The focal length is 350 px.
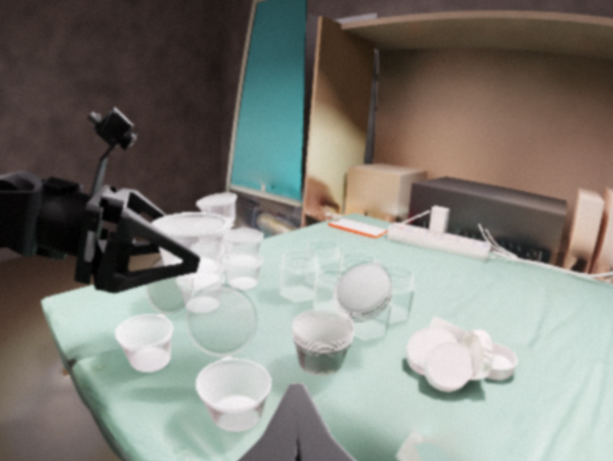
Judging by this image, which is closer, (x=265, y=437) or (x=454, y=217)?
(x=265, y=437)

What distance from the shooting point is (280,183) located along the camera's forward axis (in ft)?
3.812

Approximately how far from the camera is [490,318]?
48.0 centimetres

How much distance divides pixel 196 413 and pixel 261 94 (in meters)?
1.065

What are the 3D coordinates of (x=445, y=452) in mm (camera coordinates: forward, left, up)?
(256, -127, -203)

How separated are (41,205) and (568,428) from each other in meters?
0.543

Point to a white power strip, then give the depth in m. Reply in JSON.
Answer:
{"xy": [399, 233], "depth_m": 0.809}

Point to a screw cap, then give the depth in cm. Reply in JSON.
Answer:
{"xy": [445, 364], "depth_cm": 34.2}

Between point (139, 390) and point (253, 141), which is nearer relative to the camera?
point (139, 390)

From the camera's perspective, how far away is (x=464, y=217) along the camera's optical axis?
2.803ft

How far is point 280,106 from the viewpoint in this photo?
109.0 cm

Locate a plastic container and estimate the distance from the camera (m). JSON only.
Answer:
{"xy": [231, 319], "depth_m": 0.333}

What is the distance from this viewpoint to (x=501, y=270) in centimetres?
65.7

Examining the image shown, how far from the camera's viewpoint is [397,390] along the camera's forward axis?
0.344m

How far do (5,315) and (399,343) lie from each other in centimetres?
180.7

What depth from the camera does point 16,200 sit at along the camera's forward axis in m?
0.204

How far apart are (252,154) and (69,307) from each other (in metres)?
0.897

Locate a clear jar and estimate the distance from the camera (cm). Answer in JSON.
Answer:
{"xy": [297, 290], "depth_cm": 51.9}

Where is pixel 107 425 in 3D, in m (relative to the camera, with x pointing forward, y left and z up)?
(0.261, 0.191, -0.190)

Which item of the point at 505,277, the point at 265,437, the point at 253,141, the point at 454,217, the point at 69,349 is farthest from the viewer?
the point at 253,141

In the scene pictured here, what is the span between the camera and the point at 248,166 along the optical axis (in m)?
1.261
